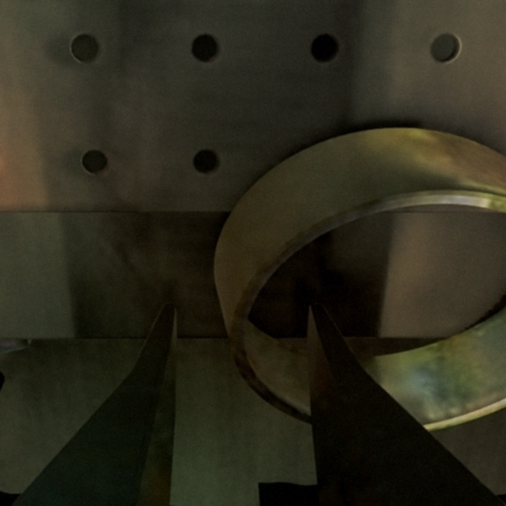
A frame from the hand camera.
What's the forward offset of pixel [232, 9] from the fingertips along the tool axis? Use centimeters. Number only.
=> 1.0
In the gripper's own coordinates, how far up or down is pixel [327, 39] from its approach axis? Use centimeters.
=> 6.4 up
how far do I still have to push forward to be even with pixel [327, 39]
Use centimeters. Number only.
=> 1.2
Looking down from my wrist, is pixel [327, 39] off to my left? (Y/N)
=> N
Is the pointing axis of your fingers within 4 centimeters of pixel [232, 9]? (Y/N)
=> N
